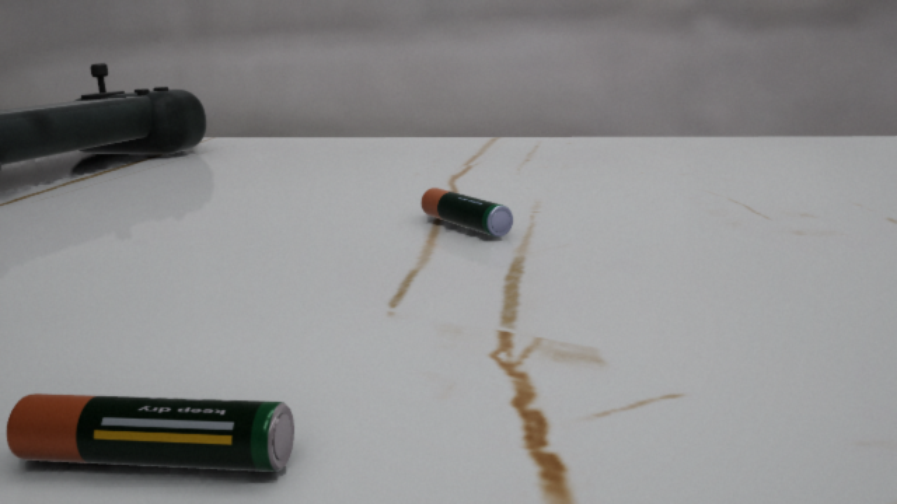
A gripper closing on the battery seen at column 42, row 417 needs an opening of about 1 cm.
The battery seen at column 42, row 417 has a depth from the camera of 13 cm.
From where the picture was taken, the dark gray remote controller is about 43 cm away.
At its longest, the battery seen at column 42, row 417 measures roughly 4 cm.
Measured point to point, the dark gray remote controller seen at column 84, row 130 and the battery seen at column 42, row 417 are 34 cm apart.
